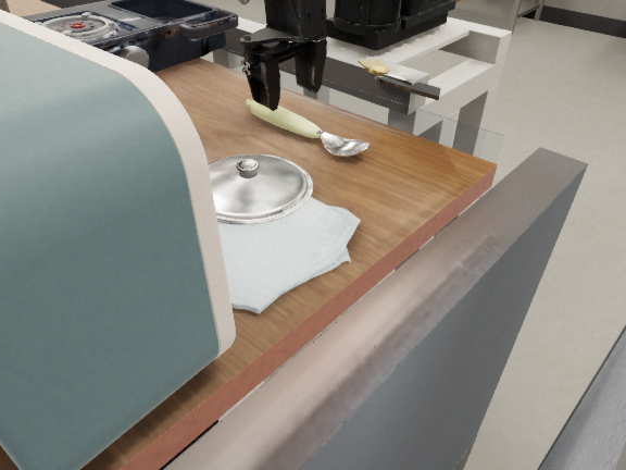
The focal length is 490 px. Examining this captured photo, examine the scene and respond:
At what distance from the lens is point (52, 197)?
0.140m

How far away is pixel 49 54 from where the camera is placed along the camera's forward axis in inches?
7.06

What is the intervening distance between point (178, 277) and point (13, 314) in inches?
2.28

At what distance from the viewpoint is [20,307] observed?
0.469ft

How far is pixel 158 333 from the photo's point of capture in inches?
7.58

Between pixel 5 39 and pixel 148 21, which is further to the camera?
pixel 148 21

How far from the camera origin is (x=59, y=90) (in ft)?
0.508

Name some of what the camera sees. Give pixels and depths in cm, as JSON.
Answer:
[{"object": "silver pot lid", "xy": [255, 186], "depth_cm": 36.4}, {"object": "light blue cloth", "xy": [267, 264], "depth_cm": 31.1}, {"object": "spoon", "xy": [339, 145], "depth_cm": 43.9}]

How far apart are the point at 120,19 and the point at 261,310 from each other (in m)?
0.466

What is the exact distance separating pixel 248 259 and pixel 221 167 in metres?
0.107

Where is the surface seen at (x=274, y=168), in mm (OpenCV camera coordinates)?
(-31, -53, 387)

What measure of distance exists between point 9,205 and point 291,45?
34.7 centimetres

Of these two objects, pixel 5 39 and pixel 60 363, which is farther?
pixel 5 39

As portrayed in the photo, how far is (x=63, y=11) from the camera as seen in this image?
1.981 ft

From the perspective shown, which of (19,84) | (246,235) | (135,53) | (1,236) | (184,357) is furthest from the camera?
(135,53)

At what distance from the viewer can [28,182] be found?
5.38 inches

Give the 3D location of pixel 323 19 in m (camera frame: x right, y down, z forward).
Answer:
(0.008, -0.178, 0.402)

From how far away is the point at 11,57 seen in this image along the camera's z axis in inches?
6.97
